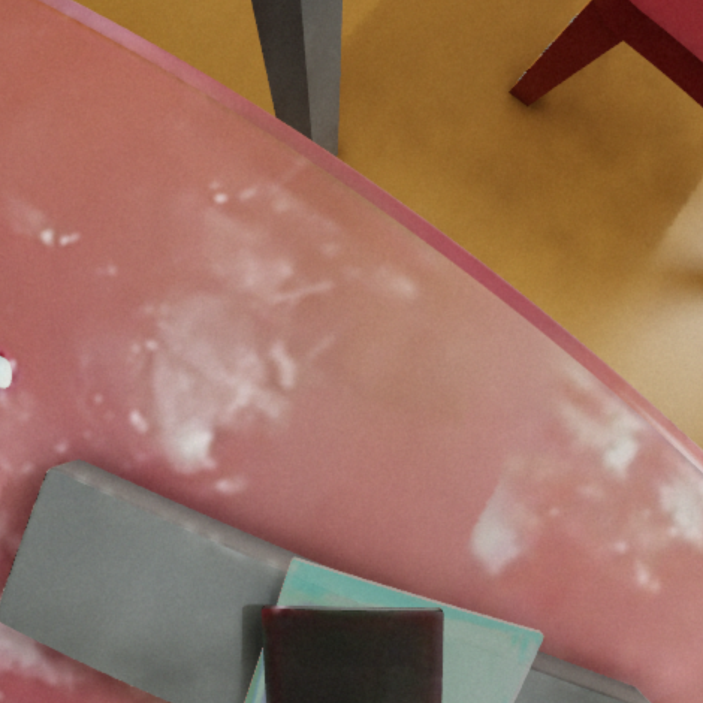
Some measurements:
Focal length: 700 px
1. Can you tell how far point (258, 355) is from the camera (millimeters)?
206
2. Say the depth of the long grey block located at (181, 621). (in millimeters)
179
3. Quick one: depth of point (45, 545) (millimeters)?
179
4. Estimate depth: point (159, 612). (in millimeters)
179
5. What's the extra depth of point (631, 252) beyond point (509, 585) (millimeters)?
579
6. Can you tell how far point (56, 340) is from the camera (millimeters)?
204
7. Depth to point (642, 503), please. (in millimeters)
207
8. Let me check the distance from point (642, 503) to the long grey block located at (181, 621). (in millimeters)
147
